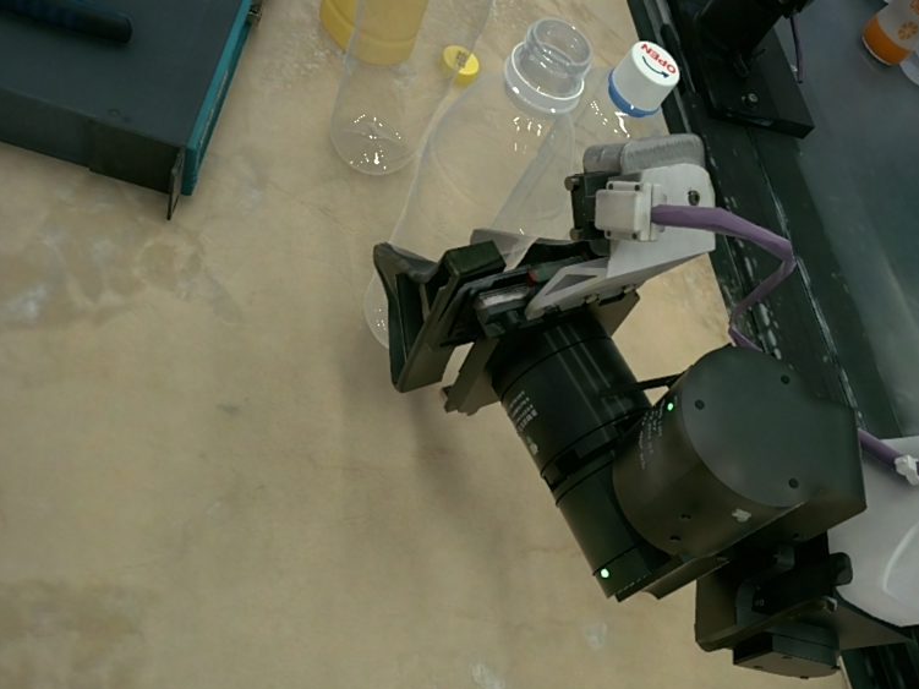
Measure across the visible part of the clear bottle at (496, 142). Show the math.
True size ≈ 5.9 cm
Edges: (439, 121), (572, 171)
Size in pixels = √((572 - 439)² + (171 - 121)²) = 142 px
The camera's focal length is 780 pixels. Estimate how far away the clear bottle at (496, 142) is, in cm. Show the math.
Distance = focal length · true size / size in pixels = 780 · 5.9 / 142 = 32.4 cm
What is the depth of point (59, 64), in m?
0.404
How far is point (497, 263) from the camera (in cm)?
30.1
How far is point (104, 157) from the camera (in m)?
0.421
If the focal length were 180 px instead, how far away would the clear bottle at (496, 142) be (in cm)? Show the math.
Distance = focal length · true size / size in pixels = 180 · 5.9 / 142 = 7.5 cm
